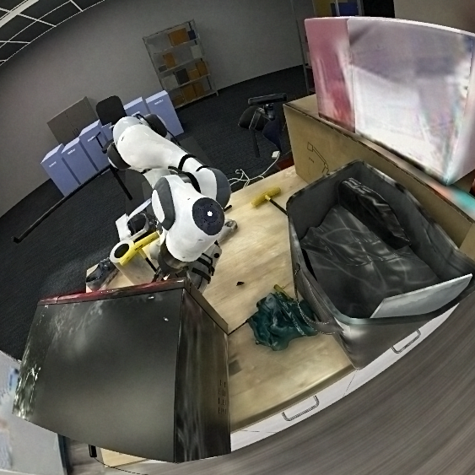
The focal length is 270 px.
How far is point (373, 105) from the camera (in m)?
0.485
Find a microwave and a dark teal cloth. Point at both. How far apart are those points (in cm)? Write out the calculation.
Microwave: pixel (111, 377), depth ≈ 38.6 cm
Dark teal cloth: pixel (275, 328), depth ≈ 61.4 cm
Offset across the image ≈ 30.6 cm
Depth offset = 61.4 − 38.6 = 22.8 cm
Total distance = √(offset across the image² + depth offset²) = √(30.6² + 22.8²) = 38.2 cm
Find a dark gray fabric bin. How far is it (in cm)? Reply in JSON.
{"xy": [358, 283], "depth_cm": 51.5}
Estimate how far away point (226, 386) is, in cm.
56.6
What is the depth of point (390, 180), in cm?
49.6
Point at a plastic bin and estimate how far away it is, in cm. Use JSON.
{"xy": [390, 101], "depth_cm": 43.5}
